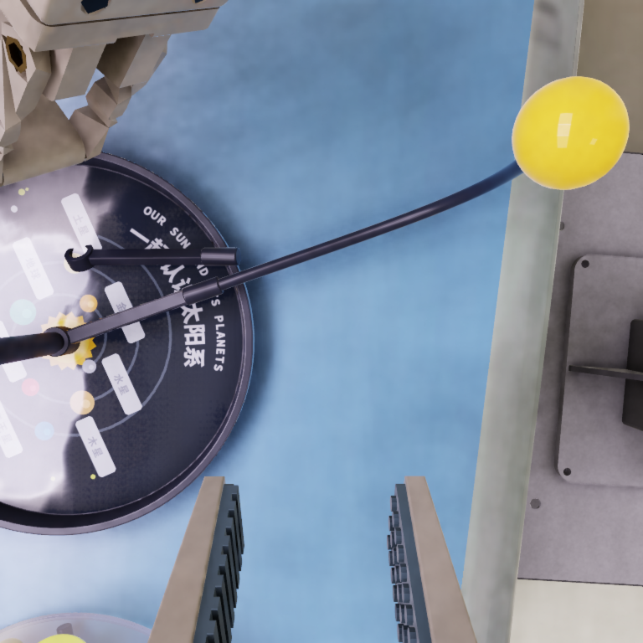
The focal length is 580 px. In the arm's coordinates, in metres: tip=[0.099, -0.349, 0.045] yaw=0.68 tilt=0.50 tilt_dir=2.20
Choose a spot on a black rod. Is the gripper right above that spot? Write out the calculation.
Black rod: pixel (188, 295)
Spot straight below the gripper: (310, 432)
Error right in the picture ≈ -0.038 m
Error up in the picture ≈ 0.049 m
Picture right, in the arm's axes = (cos(yaw), sin(yaw)) = (cos(0.68), sin(0.68)) = (0.778, 0.629)
Picture up, in the arm's axes = (-sin(yaw), cos(yaw)) = (-0.629, 0.778)
Move = error right × picture right + error up × picture up = -0.038 × (0.778, 0.629) + 0.049 × (-0.629, 0.778) = (-0.060, 0.014) m
New position = tip + move = (0.099, -0.349) + (-0.060, 0.014) = (0.039, -0.335) m
Length of the move = √((-0.060)² + 0.014²) = 0.062 m
Lined up (within 0.02 m)? 0.062 ≥ 0.02, so no
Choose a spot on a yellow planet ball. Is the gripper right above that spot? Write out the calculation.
Yellow planet ball: pixel (563, 117)
Spot straight below the gripper: (310, 432)
Error right in the picture ≈ 0.044 m
Error up in the picture ≈ 0.079 m
Picture right, in the arm's axes = (cos(yaw), sin(yaw)) = (cos(0.68), sin(0.68)) = (0.778, 0.629)
Picture up, in the arm's axes = (-sin(yaw), cos(yaw)) = (-0.629, 0.778)
Move = error right × picture right + error up × picture up = 0.044 × (0.778, 0.629) + 0.079 × (-0.629, 0.778) = (-0.015, 0.089) m
New position = tip + move = (0.099, -0.349) + (-0.015, 0.089) = (0.084, -0.260) m
Length of the move = √((-0.015)² + 0.089²) = 0.090 m
Lined up (within 0.02 m)? 0.090 ≥ 0.02, so no
